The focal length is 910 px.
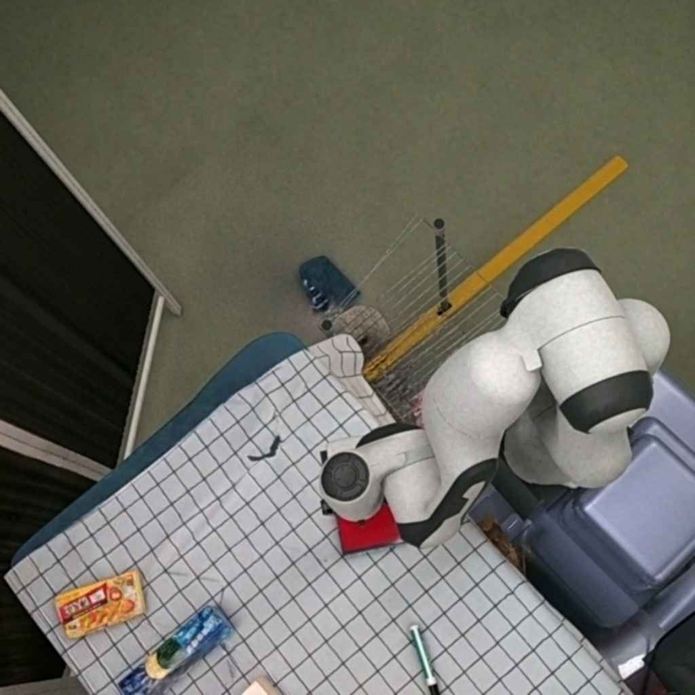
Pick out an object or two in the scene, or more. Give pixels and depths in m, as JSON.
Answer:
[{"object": "blue box", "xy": [202, 636], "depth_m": 1.577}, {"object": "yellow snack box", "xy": [114, 605], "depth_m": 1.641}, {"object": "green marker", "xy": [427, 664], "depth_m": 1.563}]

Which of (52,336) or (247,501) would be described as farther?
(52,336)

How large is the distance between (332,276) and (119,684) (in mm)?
1305

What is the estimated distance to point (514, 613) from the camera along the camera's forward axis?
158.8 cm

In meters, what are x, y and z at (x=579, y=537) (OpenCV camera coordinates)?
(0.447, 0.367, 1.745)

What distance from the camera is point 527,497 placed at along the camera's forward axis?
172.2cm

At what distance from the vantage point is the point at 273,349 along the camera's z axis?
178.0 cm

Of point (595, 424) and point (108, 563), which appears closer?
point (595, 424)

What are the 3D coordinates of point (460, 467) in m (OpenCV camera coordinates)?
(0.141, 0.150, 1.129)

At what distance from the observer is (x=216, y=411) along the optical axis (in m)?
1.754

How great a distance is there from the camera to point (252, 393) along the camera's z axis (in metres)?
1.752

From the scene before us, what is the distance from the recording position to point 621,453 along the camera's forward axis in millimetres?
1268

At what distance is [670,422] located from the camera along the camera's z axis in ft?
6.586

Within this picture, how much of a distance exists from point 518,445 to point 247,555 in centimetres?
53.6

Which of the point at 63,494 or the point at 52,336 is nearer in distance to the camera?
the point at 52,336

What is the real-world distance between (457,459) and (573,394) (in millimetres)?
200

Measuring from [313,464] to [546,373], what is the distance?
769 mm

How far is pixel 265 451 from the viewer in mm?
1717
